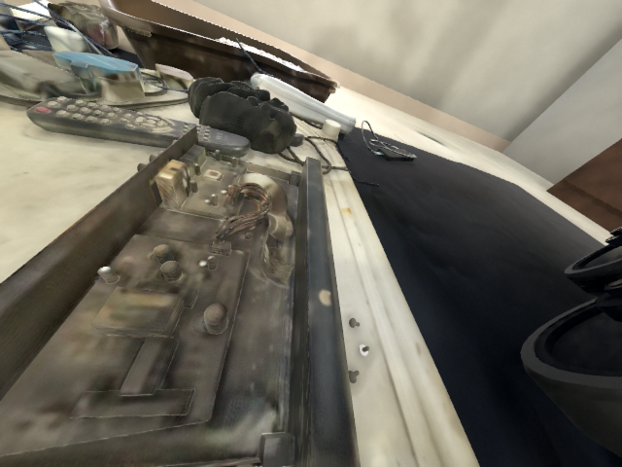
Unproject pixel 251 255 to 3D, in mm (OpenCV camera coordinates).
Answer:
(-49, 18, 151)

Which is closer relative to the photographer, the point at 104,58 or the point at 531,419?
the point at 531,419

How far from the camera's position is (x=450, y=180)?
0.60 m

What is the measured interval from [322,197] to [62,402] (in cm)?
17.9

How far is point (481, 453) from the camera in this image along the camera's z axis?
5.43 inches

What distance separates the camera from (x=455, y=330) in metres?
0.21

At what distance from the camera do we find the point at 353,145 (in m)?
0.53

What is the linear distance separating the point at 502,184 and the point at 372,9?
1.32m

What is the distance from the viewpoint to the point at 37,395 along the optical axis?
73mm

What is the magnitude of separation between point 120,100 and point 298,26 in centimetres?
152.3

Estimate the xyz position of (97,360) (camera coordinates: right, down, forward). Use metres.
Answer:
(-0.097, 0.058, 0.083)

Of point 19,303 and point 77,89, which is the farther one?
point 77,89

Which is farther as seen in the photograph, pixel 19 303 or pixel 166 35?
pixel 166 35

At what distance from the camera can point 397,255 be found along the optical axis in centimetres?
26.2

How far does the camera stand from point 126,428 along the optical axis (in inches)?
2.91

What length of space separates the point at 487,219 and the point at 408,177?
0.728 ft

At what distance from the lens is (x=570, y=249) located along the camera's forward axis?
20.25 inches
